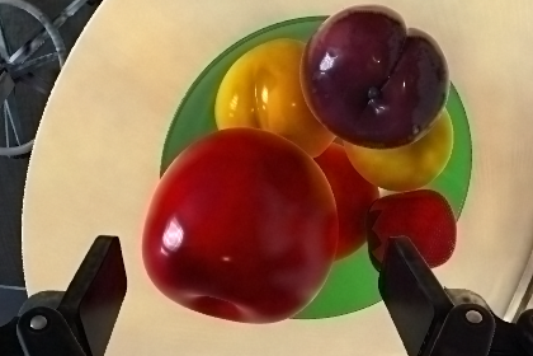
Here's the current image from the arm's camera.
<question>For a two-finger grasp, how wide is the large red fruit toy located at column 256, row 197? A rough figure will do.</question>
<answer>7 centimetres</answer>
<question>Estimate the true distance between the dark purple plum toy located at column 363, row 73 and the large red fruit toy located at column 256, row 197. A rough figure will do.</question>
<answer>5 centimetres</answer>
<question>At what distance from the camera does the dark purple plum toy located at column 363, row 73 appear? A rough figure will do.</question>
<answer>11 centimetres</answer>
